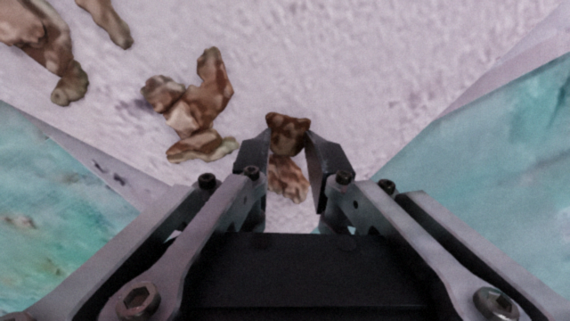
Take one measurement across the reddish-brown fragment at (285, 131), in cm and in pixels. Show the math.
Actual span ≈ 2.5 cm
Endpoints: (281, 155), (288, 116)
Apparent span = √((288 − 281)² + (155 − 116)²) = 40 px
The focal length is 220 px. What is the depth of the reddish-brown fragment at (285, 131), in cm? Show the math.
Distance from the camera = focal length × actual span ÷ apparent span = 220 × 2.5 ÷ 40 = 13.8 cm
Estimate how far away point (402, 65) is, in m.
0.14
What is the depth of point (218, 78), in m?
0.14
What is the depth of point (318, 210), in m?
0.09
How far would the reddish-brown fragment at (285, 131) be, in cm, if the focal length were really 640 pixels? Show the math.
Distance from the camera = focal length × actual span ÷ apparent span = 640 × 2.5 ÷ 40 = 40.0 cm
